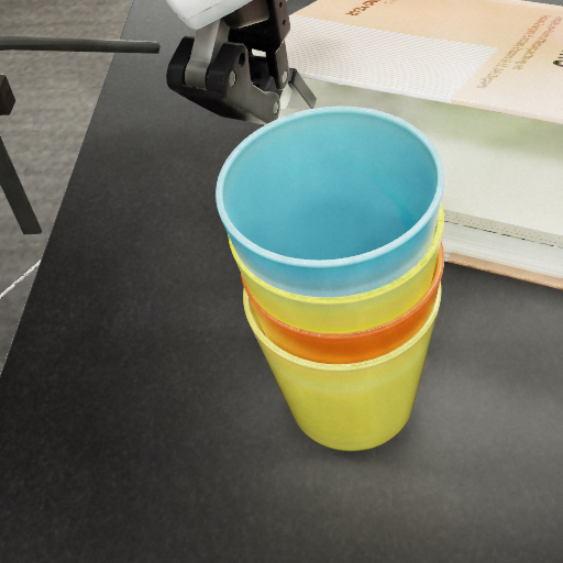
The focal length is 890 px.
The range from the camera to the orange cup at x=364, y=341 is 31.5 cm.
The range from the camera to the blue cup at x=299, y=181 is 34.8 cm.
The estimated depth of the yellow cup at x=321, y=309 from the camera is 30.0 cm.
The spot at pixel x=505, y=408 lies at roughly 40.3 cm from the camera.
The z-distance from the camera to the spot at pixel x=35, y=125 is 176.0 cm.
Measured in 3D, the distance from the blue cup at x=299, y=181 to the orange cup at x=364, y=341 is 7.2 cm.
The depth of the spot at pixel x=520, y=148 is 45.6 cm.
